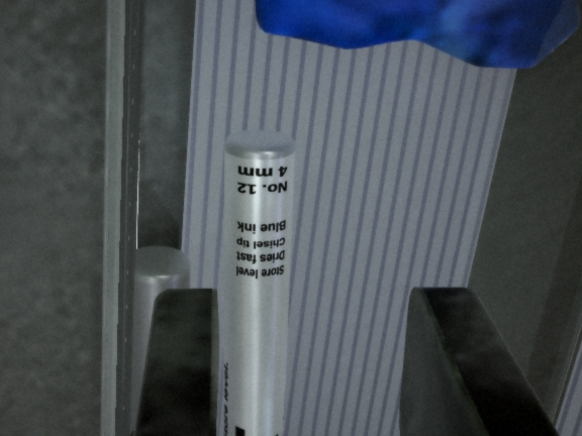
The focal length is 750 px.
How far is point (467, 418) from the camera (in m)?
0.062
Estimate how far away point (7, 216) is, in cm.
14.9
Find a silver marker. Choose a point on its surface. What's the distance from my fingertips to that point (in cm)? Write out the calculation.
Where the fingertips would meet: at (309, 370), depth ≈ 8.6 cm
Silver marker: at (257, 274), depth ≈ 13.8 cm
Ahead = object depth − fingertip depth = 13.8 − 8.6 = 5.2 cm
Right of the fingertips ≈ -0.3 cm
Down from the fingertips ≈ -0.7 cm
Distance = √(ahead² + right² + down²) = √(5.2² + (-0.3)² + (-0.7)²) = 5.3 cm
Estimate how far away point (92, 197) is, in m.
0.151
